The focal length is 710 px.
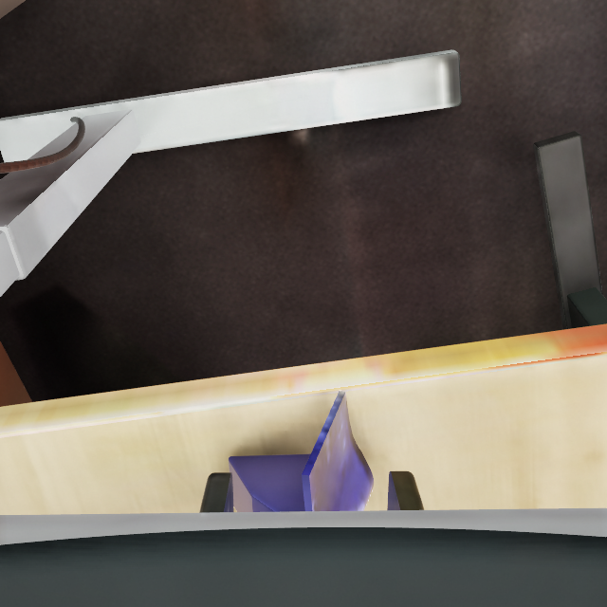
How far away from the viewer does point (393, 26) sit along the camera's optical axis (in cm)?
107.3

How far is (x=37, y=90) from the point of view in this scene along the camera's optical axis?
111.8 centimetres

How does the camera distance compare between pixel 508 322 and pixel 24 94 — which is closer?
pixel 24 94

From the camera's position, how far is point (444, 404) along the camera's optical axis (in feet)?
0.799

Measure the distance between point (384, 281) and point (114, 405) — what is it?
1.038 m

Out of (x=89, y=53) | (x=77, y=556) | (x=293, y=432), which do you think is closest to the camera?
(x=77, y=556)

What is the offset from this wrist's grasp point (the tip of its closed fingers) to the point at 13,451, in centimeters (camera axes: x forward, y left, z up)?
(5.3, 10.4, 0.2)

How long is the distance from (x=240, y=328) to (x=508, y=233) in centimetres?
50.8

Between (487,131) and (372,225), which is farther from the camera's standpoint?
(372,225)

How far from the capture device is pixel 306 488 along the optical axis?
19.5 centimetres

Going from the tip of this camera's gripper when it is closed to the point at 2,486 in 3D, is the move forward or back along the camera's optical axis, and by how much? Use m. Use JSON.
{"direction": "forward", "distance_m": 0.060}

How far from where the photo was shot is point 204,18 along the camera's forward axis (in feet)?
3.507

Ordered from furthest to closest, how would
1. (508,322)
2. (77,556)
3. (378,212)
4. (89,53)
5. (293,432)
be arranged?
(508,322), (378,212), (89,53), (293,432), (77,556)

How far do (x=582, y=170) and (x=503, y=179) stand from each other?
136 mm

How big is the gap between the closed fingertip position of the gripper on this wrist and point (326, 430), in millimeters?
21

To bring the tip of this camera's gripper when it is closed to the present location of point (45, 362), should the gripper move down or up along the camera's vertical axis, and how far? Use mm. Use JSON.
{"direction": "down", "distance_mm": 58}

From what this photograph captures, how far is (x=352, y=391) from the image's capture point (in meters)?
0.241

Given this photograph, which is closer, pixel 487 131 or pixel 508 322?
pixel 487 131

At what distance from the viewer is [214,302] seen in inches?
50.55

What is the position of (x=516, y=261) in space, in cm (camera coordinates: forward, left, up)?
(124.5, -37.5, 7.4)

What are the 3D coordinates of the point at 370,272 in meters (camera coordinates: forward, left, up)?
(1.256, -0.119, 0.055)

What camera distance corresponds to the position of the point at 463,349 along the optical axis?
0.819ft

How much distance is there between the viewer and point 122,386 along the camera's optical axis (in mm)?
1367

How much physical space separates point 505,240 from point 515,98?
0.794ft

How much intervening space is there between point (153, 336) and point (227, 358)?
0.473 feet

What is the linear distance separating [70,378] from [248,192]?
515 mm

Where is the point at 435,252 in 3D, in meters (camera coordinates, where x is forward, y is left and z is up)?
(1.239, -0.232, 0.089)
